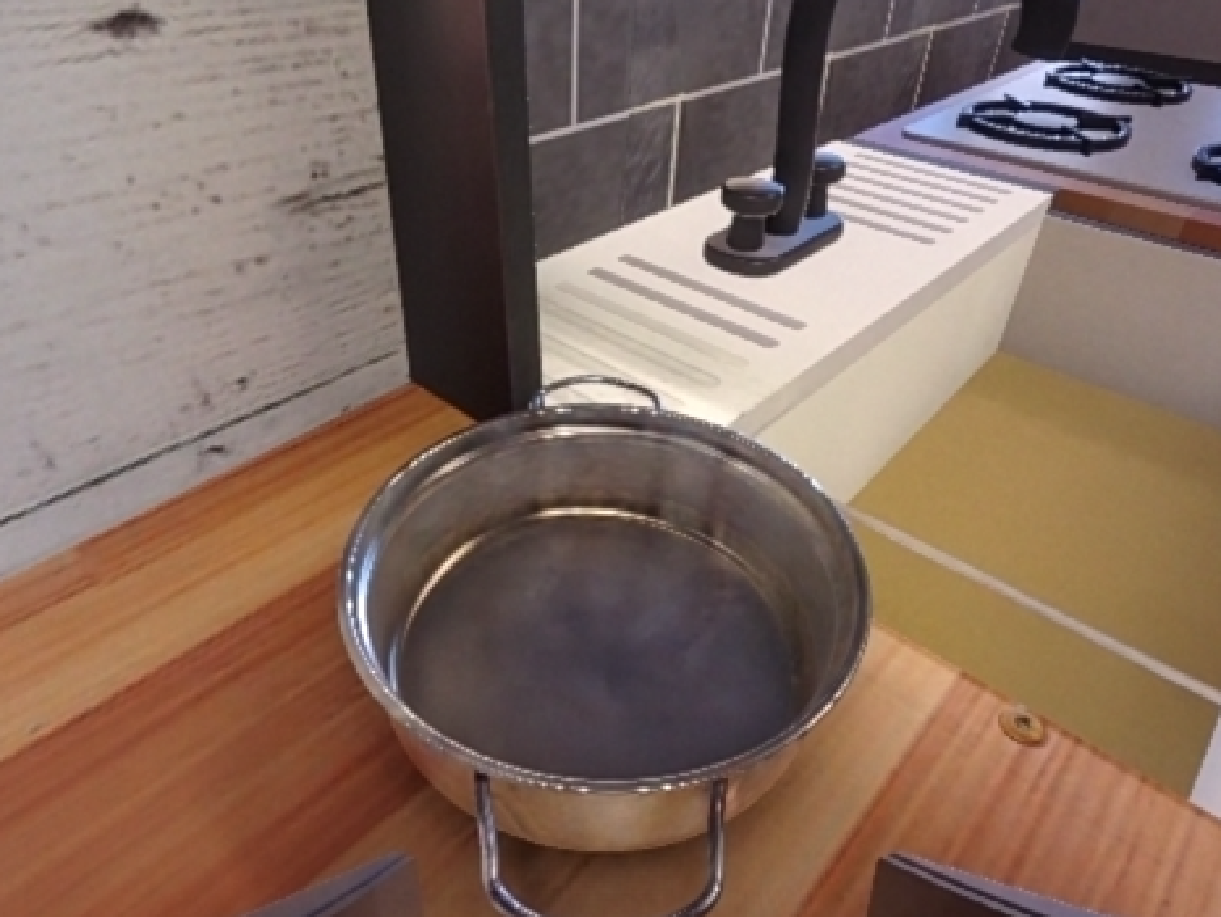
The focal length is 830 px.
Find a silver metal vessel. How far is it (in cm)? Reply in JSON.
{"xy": [541, 572], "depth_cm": 18.7}
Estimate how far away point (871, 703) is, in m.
0.163
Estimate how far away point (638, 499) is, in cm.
20.2
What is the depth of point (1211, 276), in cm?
37.9
